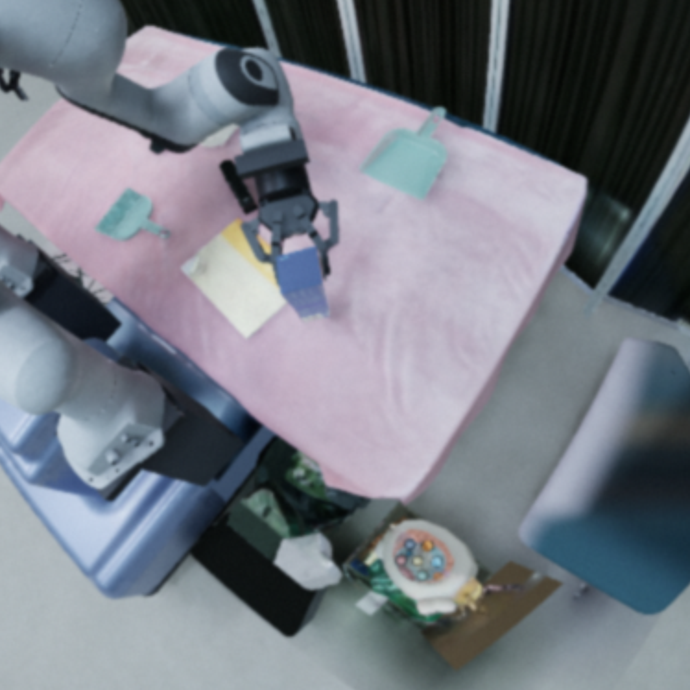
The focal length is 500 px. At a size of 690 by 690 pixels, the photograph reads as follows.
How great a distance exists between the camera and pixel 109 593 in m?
1.043

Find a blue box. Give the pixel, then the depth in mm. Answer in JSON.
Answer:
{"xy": [307, 279], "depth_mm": 593}

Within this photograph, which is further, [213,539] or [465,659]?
[213,539]

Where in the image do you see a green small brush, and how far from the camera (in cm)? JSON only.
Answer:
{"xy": [139, 213], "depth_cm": 98.1}

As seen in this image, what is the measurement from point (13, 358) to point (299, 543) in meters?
0.816

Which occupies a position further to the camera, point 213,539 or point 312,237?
point 213,539

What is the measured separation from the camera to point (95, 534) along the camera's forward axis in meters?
1.099

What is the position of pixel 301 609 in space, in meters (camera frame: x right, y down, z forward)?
(-0.090, 0.654, 1.114)

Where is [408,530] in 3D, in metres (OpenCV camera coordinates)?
(0.150, 0.420, 1.079)

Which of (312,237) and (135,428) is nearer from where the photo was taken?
(312,237)

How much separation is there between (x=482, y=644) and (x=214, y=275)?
99.8 centimetres

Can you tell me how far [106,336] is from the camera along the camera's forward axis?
1.256 meters

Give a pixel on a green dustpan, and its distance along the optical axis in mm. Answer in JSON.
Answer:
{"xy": [393, 166], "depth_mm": 941}

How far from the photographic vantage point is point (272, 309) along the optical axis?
33.73 inches

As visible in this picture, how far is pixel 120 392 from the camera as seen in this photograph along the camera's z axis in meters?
0.686

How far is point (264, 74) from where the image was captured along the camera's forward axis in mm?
561

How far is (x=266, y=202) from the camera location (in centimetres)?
64.3

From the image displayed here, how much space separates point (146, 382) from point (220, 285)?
0.229 metres

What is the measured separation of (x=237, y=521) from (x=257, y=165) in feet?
2.923

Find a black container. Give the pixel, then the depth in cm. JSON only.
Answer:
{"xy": [268, 576], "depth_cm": 115.3}

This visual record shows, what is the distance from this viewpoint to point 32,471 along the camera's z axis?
2.805 ft
